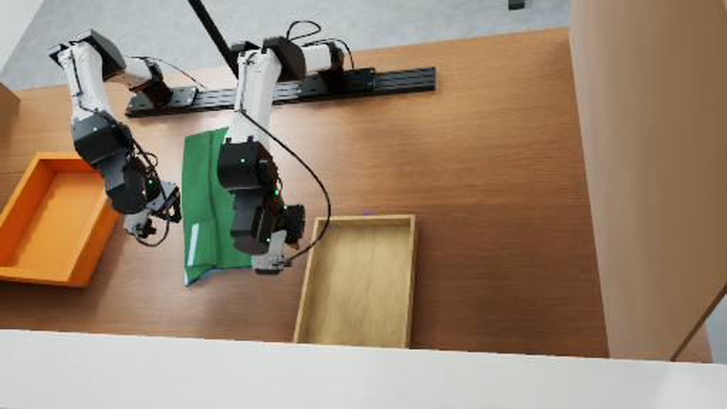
Along the camera's viewing axis, pixel (16, 249) is 137.2cm out.
The distance from the camera to pixel (229, 394) is 62.3cm.
Pixel (554, 386) lies at roughly 55.3cm from the camera.
Pixel (690, 66) sits 43.9cm from the camera.
The camera is separated from pixel (685, 377) by 53.2cm.
The camera's distance to pixel (41, 183) comes out to 143.9cm.
Relative to the camera, pixel (0, 87) sits at a depth of 164.5cm.
